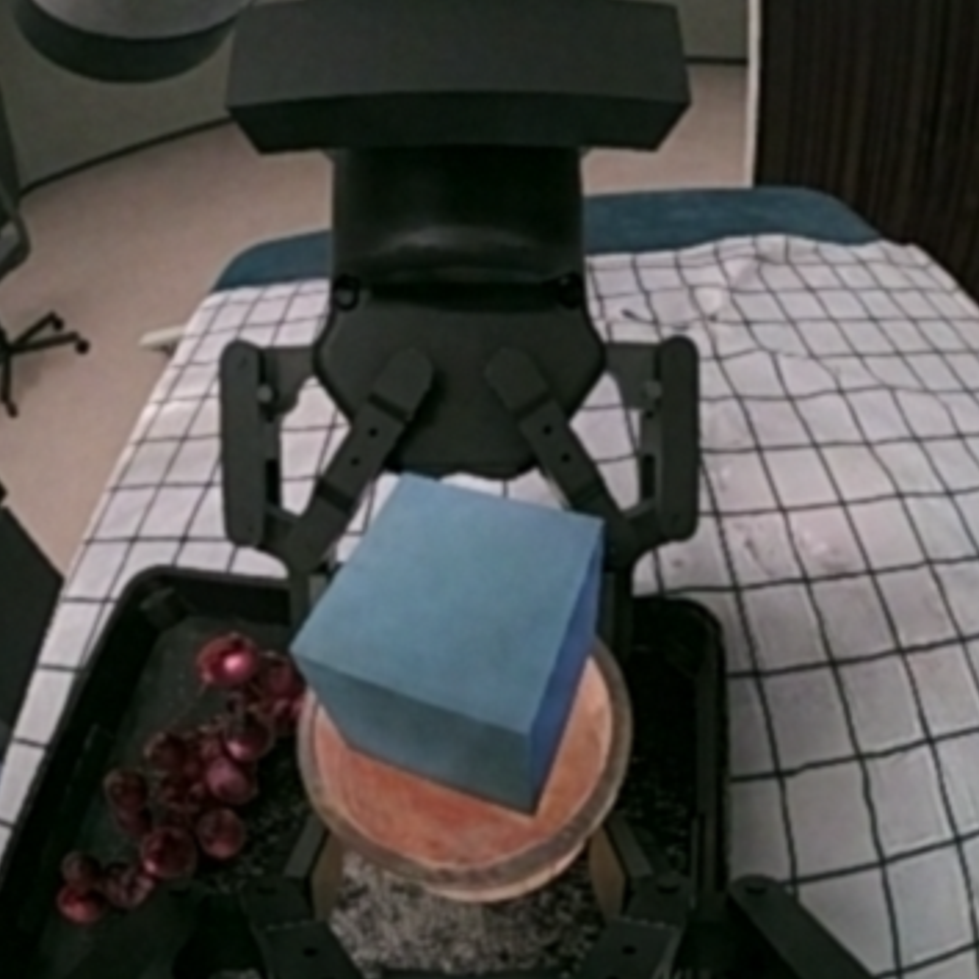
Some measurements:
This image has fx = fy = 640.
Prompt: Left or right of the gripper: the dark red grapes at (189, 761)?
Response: Left.

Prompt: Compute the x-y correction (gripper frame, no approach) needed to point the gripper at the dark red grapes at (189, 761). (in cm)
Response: Left by 11.0 centimeters, then down by 1.1 centimeters.

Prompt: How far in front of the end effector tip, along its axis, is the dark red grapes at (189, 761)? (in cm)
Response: 7.1 centimeters.

